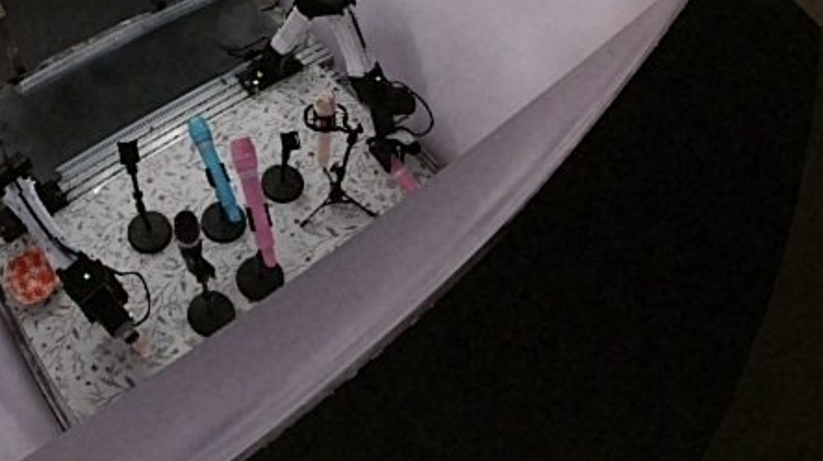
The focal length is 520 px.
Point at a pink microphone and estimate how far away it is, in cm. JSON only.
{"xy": [265, 236], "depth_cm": 90.5}
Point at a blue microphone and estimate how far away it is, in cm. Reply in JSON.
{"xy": [197, 134], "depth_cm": 106.4}
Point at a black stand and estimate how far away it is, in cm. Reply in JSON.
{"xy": [154, 226], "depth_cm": 120.1}
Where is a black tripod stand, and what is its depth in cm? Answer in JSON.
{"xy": [338, 199], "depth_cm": 127.2}
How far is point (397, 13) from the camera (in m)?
1.32
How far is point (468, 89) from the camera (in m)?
1.27
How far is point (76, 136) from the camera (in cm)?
132.1
